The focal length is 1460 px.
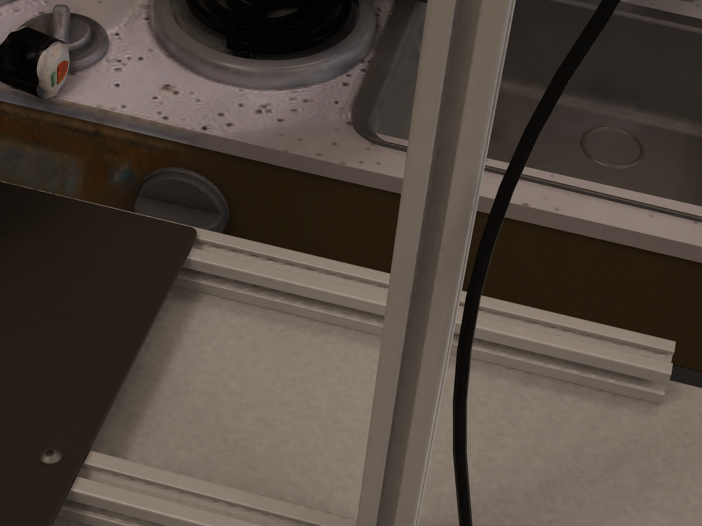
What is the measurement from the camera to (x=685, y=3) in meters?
0.927

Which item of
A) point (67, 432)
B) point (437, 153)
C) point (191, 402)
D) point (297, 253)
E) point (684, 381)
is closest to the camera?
point (437, 153)

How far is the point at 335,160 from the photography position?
79.0 centimetres

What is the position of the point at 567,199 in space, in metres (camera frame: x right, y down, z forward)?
(0.116, -0.034, 0.782)

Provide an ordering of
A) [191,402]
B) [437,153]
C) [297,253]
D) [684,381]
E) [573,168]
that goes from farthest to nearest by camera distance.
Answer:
[573,168] > [684,381] > [297,253] > [191,402] > [437,153]

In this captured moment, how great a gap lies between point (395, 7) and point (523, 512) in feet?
1.356

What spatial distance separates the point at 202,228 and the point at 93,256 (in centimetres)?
20.2

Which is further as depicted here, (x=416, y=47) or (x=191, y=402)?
(x=416, y=47)

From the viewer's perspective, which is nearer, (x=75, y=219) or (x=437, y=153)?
(x=437, y=153)

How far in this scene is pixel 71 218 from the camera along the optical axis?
25.09 inches

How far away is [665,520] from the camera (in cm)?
57.4

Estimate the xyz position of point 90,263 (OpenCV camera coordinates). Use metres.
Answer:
(-0.110, 0.000, 0.618)

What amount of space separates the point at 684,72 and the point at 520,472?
0.418 m

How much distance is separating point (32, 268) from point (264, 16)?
0.301 metres

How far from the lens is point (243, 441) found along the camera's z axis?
0.585 m

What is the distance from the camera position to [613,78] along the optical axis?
3.076 ft

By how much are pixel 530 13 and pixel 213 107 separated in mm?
231

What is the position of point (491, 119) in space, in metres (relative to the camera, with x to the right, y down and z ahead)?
(0.038, -0.038, 0.392)

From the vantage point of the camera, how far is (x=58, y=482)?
1.758 ft

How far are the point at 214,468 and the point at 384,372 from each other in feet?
0.483

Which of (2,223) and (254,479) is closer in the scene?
(254,479)

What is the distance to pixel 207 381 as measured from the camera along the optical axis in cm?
60.7

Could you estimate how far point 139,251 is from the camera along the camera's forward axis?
0.626m
